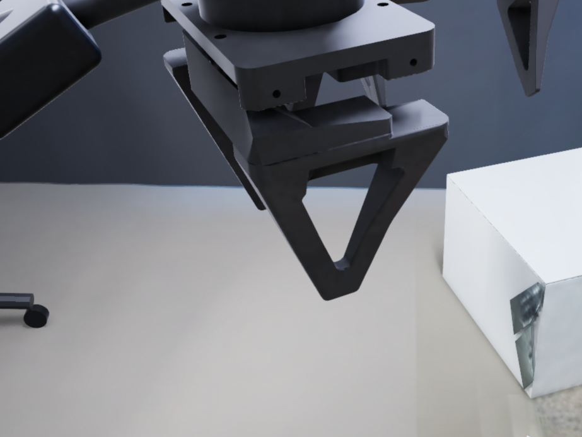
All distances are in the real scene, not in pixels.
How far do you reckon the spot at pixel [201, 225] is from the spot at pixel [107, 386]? 2.1 feet
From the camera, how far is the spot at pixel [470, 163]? 7.3 feet
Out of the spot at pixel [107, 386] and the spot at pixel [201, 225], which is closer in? The spot at pixel [107, 386]
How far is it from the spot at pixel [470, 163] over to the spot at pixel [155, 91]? 3.2 feet
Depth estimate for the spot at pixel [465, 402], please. 5.2 feet
